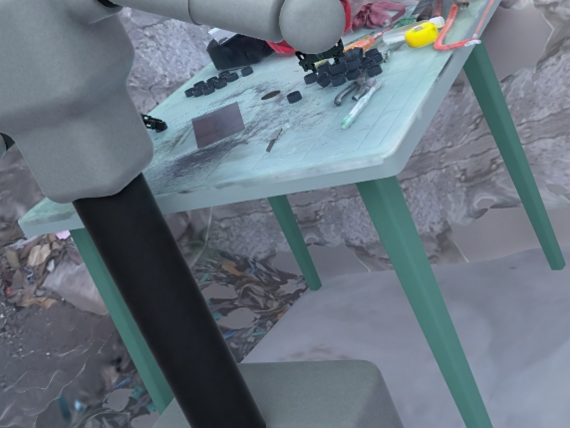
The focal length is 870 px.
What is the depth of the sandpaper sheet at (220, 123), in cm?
187.9
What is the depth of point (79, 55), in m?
1.313
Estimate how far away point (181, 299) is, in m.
1.511
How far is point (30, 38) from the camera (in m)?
1.277
